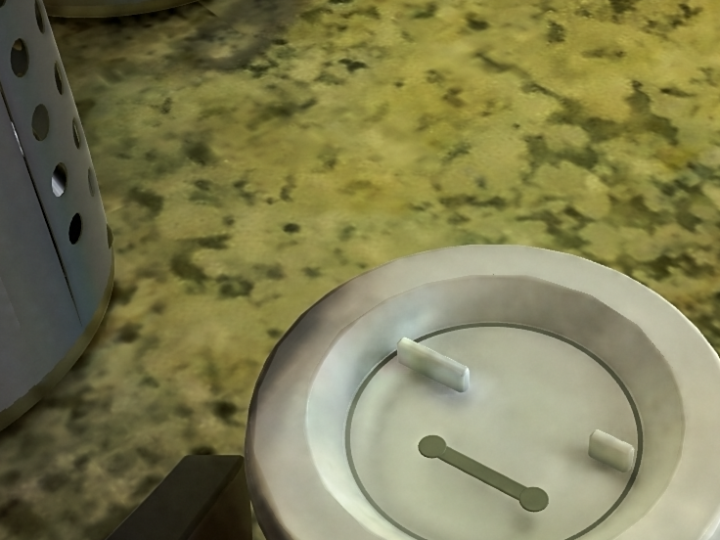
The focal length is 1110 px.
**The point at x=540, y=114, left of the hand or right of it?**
Right

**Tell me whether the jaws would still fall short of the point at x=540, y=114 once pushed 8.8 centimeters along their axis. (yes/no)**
Yes

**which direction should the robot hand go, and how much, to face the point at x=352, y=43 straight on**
4.5 centimeters left, 8.6 centimeters up

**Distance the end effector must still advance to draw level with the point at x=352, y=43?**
23.8 centimeters

